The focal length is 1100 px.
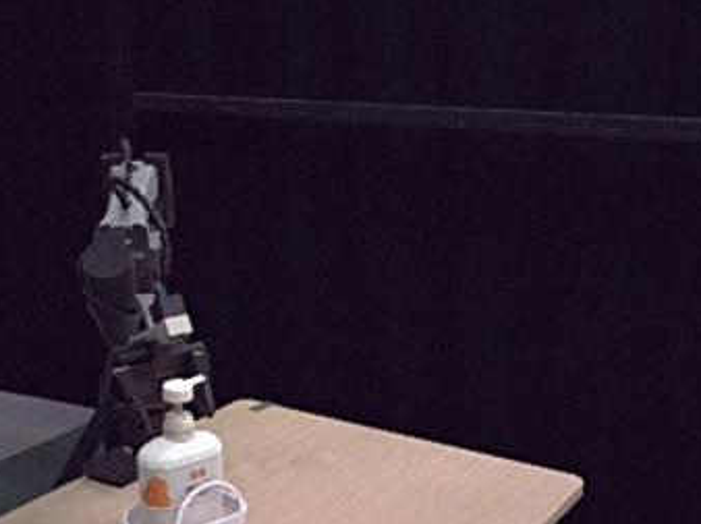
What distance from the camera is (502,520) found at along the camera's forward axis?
1.428 meters

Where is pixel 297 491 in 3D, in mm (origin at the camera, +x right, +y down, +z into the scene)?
(-73, 318, 1503)

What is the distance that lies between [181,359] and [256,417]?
54.0 centimetres

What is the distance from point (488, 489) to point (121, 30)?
1.624 metres

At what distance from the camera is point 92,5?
2.622 metres

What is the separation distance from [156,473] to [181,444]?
0.042m

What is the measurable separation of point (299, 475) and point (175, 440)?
0.398 m

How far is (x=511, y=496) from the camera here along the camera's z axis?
4.925ft

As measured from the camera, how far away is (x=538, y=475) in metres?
1.569

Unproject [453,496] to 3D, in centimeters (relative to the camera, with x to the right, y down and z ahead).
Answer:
(14.0, 32.0, 149.8)

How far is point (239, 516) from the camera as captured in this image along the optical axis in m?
1.232

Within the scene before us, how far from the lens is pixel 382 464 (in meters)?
1.597

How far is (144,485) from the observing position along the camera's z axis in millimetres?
1185

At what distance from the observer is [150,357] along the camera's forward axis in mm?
1234

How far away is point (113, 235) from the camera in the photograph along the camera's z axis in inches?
49.34

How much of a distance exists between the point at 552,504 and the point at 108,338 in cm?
63.6

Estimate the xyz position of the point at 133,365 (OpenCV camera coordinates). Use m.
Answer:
(-0.251, 0.120, 1.254)
